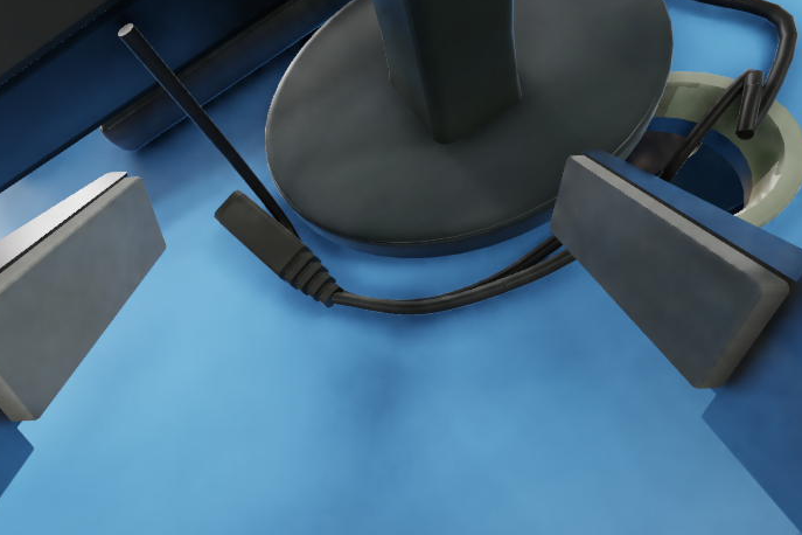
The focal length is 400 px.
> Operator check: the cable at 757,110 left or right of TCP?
Right.
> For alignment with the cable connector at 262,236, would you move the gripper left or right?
Left.
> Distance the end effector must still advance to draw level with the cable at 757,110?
~5.0 cm.
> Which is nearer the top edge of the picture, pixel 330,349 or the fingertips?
The fingertips.
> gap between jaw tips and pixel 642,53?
~12.9 cm.
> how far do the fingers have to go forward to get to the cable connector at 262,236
~5.5 cm.
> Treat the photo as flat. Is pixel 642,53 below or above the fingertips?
Above.
